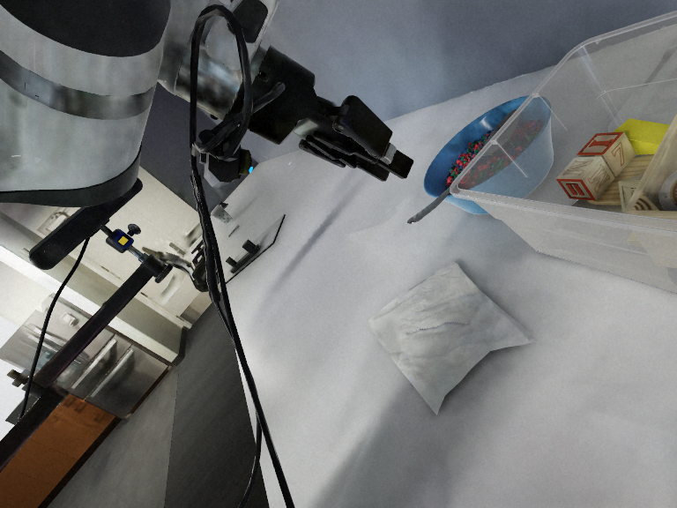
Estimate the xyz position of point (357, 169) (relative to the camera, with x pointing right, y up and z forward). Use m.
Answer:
(0.054, 0.239, 1.060)

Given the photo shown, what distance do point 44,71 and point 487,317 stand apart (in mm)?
393

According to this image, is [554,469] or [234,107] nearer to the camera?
[554,469]

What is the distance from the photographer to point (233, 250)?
1.66 meters

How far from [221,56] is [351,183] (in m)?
0.74

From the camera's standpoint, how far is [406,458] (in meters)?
0.34

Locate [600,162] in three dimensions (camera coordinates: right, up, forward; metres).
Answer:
(0.246, 0.086, 0.350)

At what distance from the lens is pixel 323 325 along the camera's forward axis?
2.012 feet

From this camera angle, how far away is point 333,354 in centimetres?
53.9

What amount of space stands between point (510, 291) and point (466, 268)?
77 millimetres

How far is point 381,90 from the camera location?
3.455 feet

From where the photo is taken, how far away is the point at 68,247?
0.50 metres

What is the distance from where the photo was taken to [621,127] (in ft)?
1.22

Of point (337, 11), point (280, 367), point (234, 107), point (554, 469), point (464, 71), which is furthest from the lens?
point (337, 11)

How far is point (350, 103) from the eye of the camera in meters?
0.32

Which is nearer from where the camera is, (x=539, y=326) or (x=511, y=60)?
(x=539, y=326)

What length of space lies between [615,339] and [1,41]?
439 mm
